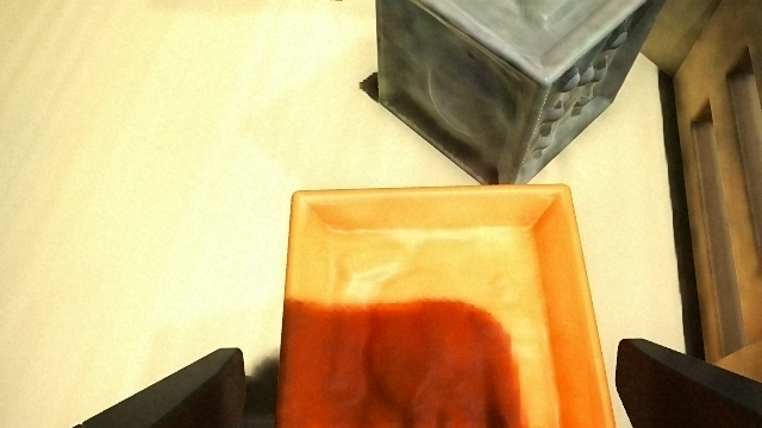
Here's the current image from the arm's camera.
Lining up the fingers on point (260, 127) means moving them 48 millimetres left and 37 millimetres up.
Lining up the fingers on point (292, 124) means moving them 38 millimetres left and 38 millimetres up.
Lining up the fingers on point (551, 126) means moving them 39 millimetres right and 40 millimetres up.
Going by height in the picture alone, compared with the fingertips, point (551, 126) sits higher.
